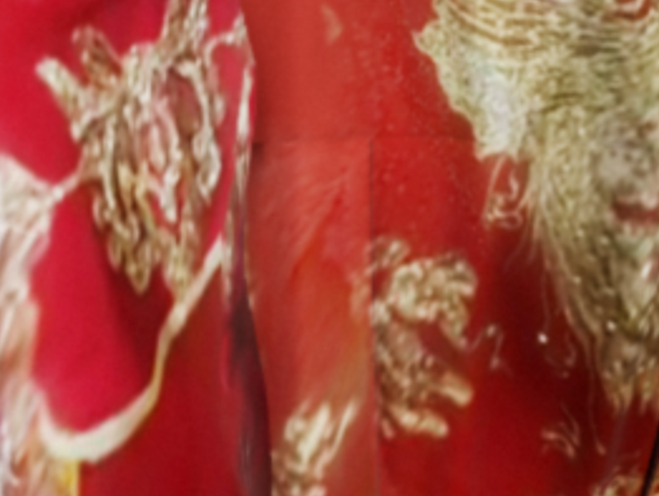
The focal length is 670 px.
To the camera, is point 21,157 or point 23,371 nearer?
point 21,157

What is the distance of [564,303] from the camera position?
0.296 meters

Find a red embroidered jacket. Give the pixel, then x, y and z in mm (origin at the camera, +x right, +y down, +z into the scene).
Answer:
[446, 414], at (58, 82, 323)

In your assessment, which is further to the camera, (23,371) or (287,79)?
(287,79)

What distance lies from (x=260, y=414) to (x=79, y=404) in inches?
5.30

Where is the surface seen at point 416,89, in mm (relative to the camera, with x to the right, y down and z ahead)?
(34, -66, 273)

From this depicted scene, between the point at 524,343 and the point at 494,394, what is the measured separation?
1.22 inches

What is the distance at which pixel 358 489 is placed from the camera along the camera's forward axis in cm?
36.1

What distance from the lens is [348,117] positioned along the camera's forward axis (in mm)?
280

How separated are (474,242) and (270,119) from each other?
101 mm

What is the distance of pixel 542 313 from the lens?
30.0 cm

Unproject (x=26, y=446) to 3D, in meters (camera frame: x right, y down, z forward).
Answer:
(-0.124, 0.073, 0.243)

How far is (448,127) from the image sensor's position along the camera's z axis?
0.277 metres

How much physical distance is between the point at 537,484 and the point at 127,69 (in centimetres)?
29.1

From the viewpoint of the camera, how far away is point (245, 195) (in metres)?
0.303

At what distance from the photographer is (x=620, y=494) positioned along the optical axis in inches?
13.16

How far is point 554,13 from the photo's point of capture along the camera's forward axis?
0.246m
